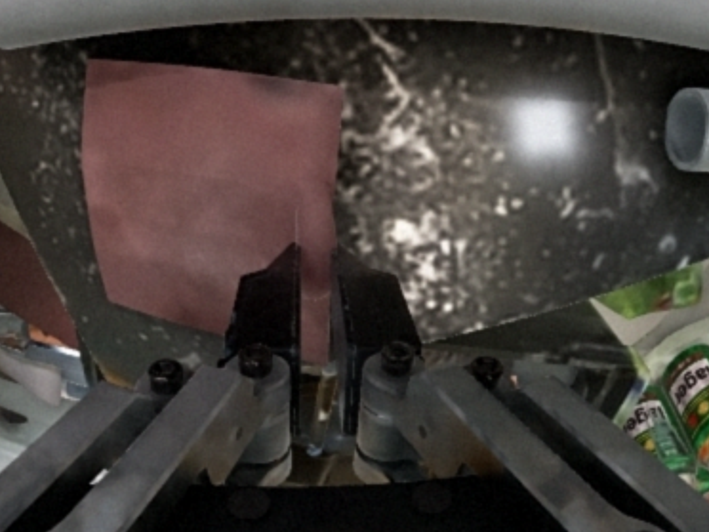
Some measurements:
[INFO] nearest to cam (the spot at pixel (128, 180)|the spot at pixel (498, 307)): The spot at pixel (128, 180)
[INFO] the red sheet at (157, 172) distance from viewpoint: 15.2 cm
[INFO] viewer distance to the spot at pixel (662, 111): 14.3 cm
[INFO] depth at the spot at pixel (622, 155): 15.1 cm
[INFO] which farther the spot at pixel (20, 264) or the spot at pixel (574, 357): The spot at pixel (20, 264)
